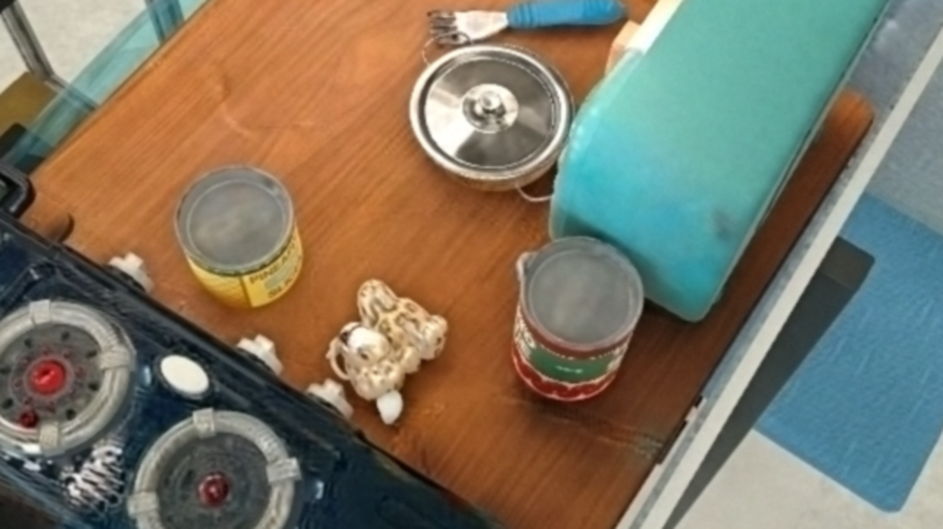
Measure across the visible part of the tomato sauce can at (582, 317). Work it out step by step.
Actual size ≈ 6.4 cm
Endpoints: (517, 316), (637, 319)
Size in pixels = √((637 − 517)² + (319 − 316)²) = 120 px
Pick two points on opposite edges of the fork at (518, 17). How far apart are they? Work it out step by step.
Actual size ≈ 12.7 cm
Endpoints: (431, 29), (620, 4)
Size in pixels = √((620 − 431)² + (29 − 4)²) = 191 px
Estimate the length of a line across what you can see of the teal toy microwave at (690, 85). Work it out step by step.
Actual size ≈ 11.8 cm
Endpoints: (611, 44), (806, 147)
Size in pixels = √((806 − 611)² + (147 − 44)²) = 221 px
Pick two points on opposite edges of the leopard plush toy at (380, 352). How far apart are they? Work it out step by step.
Actual size ≈ 6.0 cm
Endpoints: (357, 392), (411, 301)
Size in pixels = √((411 − 357)² + (392 − 301)²) = 106 px
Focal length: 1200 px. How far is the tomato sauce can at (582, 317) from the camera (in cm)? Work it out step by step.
Distance = focal length × actual size ÷ size in pixels = 1200 × 6.4 ÷ 120 = 64.0 cm
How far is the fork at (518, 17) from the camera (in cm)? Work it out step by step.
Distance = focal length × actual size ÷ size in pixels = 1200 × 12.7 ÷ 191 = 79.8 cm
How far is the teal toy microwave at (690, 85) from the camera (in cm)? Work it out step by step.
Distance = focal length × actual size ÷ size in pixels = 1200 × 11.8 ÷ 221 = 64.1 cm
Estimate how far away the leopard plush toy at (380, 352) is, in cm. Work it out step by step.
Distance = focal length × actual size ÷ size in pixels = 1200 × 6.0 ÷ 106 = 67.9 cm
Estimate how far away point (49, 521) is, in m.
0.61
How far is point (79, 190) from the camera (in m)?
0.74
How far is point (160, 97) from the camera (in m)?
0.78
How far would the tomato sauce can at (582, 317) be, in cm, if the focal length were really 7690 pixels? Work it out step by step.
Distance = focal length × actual size ÷ size in pixels = 7690 × 6.4 ÷ 120 = 410.1 cm
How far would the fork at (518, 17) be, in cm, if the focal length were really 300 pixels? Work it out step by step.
Distance = focal length × actual size ÷ size in pixels = 300 × 12.7 ÷ 191 = 19.9 cm
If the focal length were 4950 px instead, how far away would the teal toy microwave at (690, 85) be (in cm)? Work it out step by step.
Distance = focal length × actual size ÷ size in pixels = 4950 × 11.8 ÷ 221 = 264.3 cm
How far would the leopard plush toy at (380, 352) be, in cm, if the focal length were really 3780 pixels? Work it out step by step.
Distance = focal length × actual size ÷ size in pixels = 3780 × 6.0 ÷ 106 = 214.0 cm
